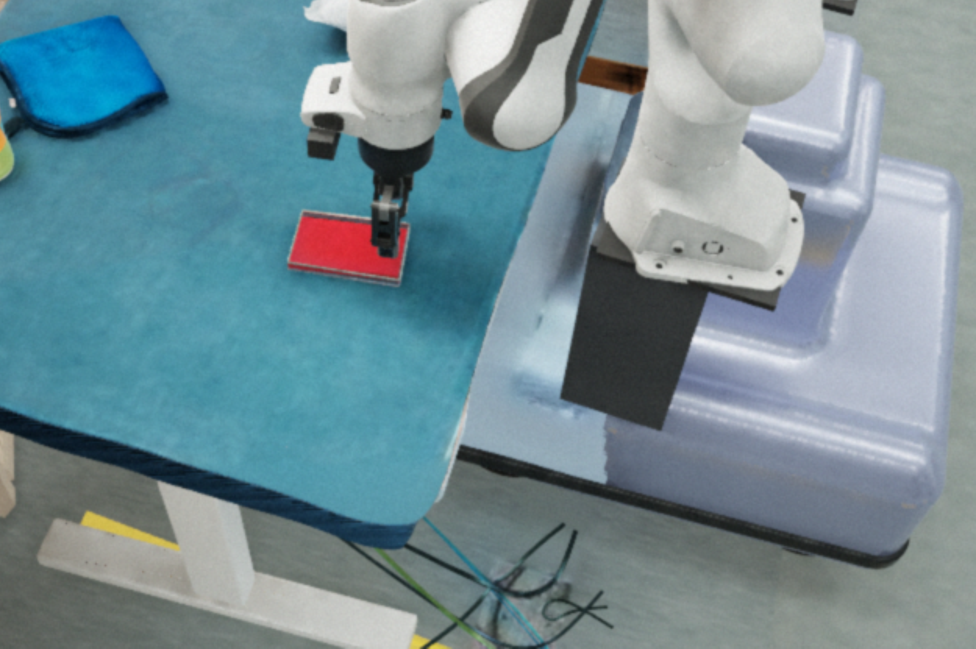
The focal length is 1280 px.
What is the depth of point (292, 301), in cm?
136.9
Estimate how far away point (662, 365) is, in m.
1.57
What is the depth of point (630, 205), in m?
1.39
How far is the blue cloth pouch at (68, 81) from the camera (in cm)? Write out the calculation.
Physical size ≈ 16.0 cm
Edges: (12, 95), (148, 62)
Size in the image = √((148 − 12)² + (95 − 62)²) = 140 px
Distance from the camera = focal length × physical size ÷ size in the image = 1280 × 16.0 ÷ 140 = 146.3 cm
